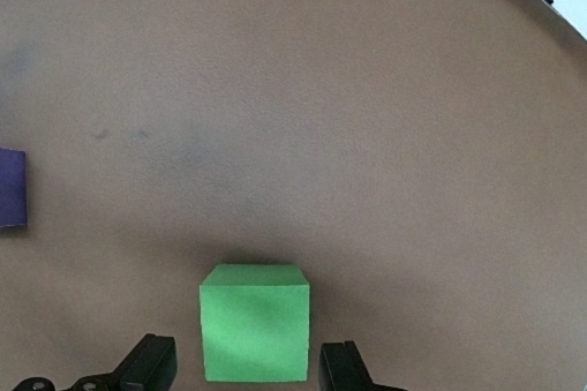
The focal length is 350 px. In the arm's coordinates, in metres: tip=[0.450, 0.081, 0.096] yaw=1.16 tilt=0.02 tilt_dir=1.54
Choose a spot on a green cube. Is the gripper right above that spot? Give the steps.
Green cube: at (240, 307)
Where the gripper would land: (250, 334)
Offset right in the image ≈ -0.005 m
Offset up in the image ≈ 0.016 m
Image right, in the arm's axes = (cos(yaw), sin(yaw)) = (cos(1.16), sin(1.16)) = (0.399, 0.917)
Image up, in the arm's axes = (-sin(yaw), cos(yaw)) = (-0.917, 0.399)
Move = offset right · image right + offset up · image up = -0.005 · (0.399, 0.917) + 0.016 · (-0.917, 0.399) = (-0.017, 0.002) m
Goal = tip + move = (0.450, 0.081) + (-0.017, 0.002) = (0.433, 0.083) m
Distance to move = √((-0.017)² + 0.002²) = 0.017 m
Lined up (within 0.02 m)? 0.017 < 0.02, so yes
